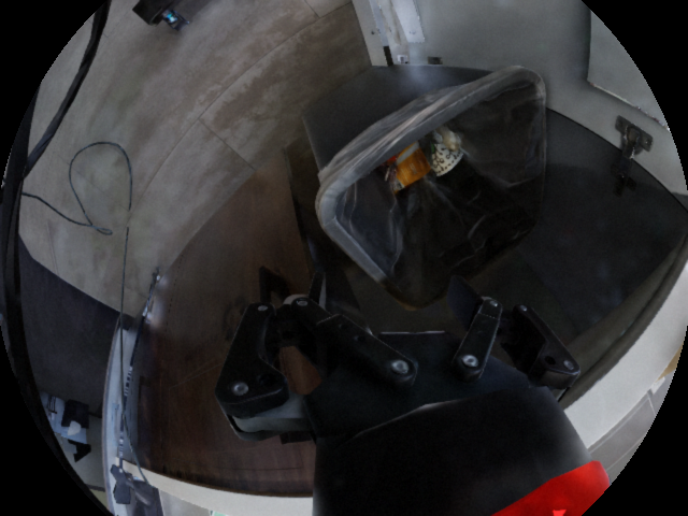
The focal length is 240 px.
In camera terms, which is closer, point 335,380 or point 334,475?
point 334,475

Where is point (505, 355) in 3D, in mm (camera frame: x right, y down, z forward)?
(476, 286, 560)

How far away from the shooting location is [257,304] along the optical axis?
4.20 inches

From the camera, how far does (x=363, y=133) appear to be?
10.99 inches

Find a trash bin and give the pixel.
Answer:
(496, 145)

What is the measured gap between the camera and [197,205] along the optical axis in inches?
29.58

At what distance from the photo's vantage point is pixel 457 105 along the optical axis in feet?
0.697

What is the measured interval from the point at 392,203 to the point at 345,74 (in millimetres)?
460

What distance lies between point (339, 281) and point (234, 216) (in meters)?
0.343

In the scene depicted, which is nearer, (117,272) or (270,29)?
(270,29)

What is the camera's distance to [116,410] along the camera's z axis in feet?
2.064

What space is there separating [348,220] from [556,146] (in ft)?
1.240

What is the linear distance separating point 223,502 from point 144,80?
38.13 inches

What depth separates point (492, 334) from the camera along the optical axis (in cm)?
8.2

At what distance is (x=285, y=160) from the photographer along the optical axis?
0.556m

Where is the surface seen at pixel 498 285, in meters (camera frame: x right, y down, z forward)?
(0.502, 0.089, 0.672)

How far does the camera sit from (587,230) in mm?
282
